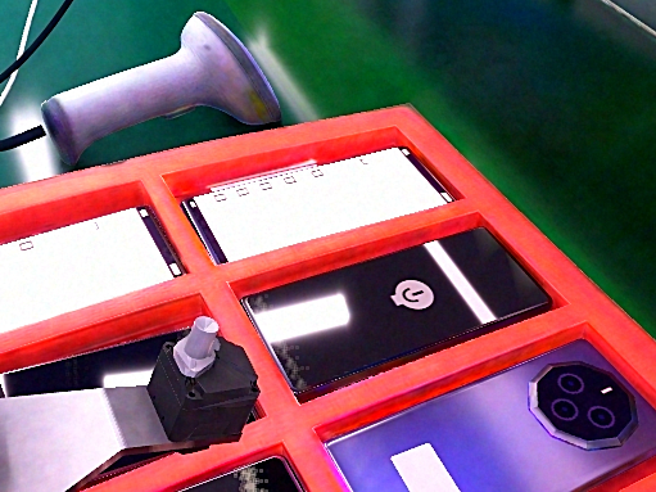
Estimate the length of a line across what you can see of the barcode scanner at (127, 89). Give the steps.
Real size ≈ 14.9 cm
Edge pixels: (39, 109), (255, 62)
Size in pixels = √((255 - 39)² + (109 - 62)²) = 221 px
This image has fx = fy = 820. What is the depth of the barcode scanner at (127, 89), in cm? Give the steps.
Distance = focal length · real size / size in pixels = 820 · 14.9 / 221 = 55.3 cm
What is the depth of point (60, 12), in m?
0.62
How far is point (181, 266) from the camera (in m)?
0.46
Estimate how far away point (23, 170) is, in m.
0.57
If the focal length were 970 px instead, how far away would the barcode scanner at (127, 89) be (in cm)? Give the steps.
Distance = focal length · real size / size in pixels = 970 · 14.9 / 221 = 65.4 cm
